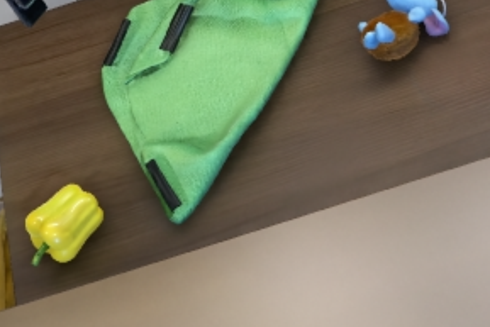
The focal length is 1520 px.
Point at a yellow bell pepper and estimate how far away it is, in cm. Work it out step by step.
Position in the image: (63, 238)
Opposite edges: (36, 247), (96, 200)
Size in the image = √((96 − 36)² + (247 − 200)²) = 76 px
Physical size ≈ 6.3 cm
Distance from the camera = focal length × physical size / size in the image = 1520 × 6.3 / 76 = 126.0 cm
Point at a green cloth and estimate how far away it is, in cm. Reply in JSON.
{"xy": [241, 14], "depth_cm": 135.1}
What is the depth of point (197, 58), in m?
1.345
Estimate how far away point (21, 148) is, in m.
1.341
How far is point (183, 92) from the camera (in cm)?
132.9
